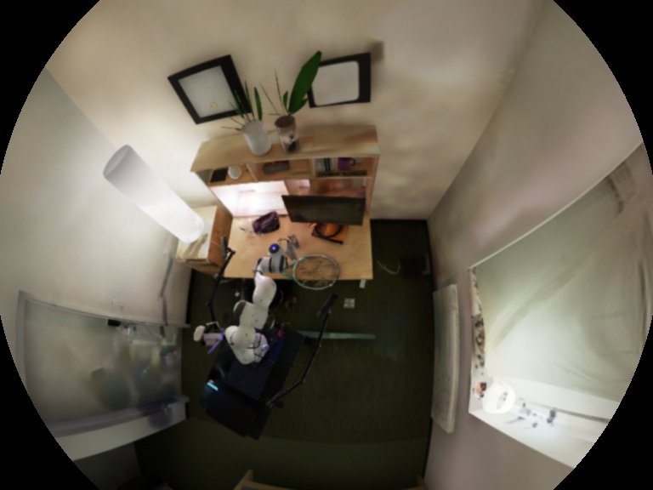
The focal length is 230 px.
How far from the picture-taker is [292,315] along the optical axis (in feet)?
7.87

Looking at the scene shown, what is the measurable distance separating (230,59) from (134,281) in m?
1.98

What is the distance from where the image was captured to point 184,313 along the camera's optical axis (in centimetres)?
233.7

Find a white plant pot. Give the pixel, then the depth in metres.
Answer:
[256,138], 1.134 metres

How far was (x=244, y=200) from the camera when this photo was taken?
75.19 inches

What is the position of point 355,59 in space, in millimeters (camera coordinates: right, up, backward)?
(144, 911, -866)

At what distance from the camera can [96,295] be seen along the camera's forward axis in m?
1.14

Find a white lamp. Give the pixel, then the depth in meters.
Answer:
(146, 186), 1.191 meters

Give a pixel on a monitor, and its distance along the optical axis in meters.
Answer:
(335, 210), 1.537 meters

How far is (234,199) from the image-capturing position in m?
1.96

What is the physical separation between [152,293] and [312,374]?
187.0 cm

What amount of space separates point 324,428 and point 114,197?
3032mm

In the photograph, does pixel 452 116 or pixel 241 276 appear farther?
pixel 241 276

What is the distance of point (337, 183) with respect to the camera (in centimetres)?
189.0

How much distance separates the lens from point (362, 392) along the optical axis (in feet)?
6.75

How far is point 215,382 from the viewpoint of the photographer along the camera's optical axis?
149.2cm

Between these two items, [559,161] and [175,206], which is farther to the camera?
[175,206]

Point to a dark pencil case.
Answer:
[258, 226]

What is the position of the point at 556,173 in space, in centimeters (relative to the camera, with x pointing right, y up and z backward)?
(105.3, 32.5, -63.8)

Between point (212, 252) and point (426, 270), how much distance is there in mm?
2280
